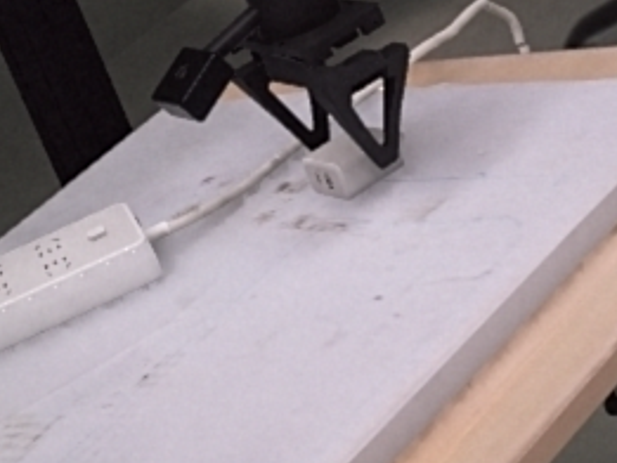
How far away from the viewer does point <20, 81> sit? Looks like 10.2 ft.
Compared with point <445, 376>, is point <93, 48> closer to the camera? No
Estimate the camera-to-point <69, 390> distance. About 4.9 ft from the camera.
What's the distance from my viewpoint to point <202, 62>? I'd estimate 5.0 ft.
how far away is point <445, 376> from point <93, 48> 6.0 ft
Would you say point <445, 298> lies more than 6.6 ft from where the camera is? No
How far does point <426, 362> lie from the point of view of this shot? Somewhere near 4.5 ft.
